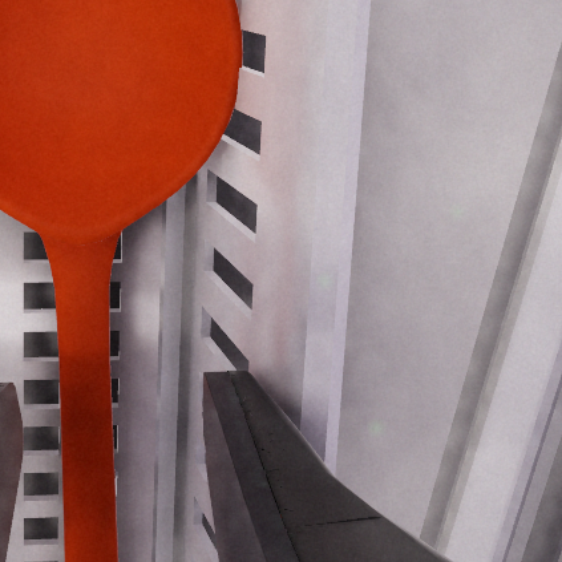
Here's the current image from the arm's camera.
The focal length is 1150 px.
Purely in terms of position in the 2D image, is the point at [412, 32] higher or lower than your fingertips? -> higher
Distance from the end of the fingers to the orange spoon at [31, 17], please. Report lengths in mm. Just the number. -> 43
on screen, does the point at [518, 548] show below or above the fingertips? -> below
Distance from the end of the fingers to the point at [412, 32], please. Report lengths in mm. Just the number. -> 65
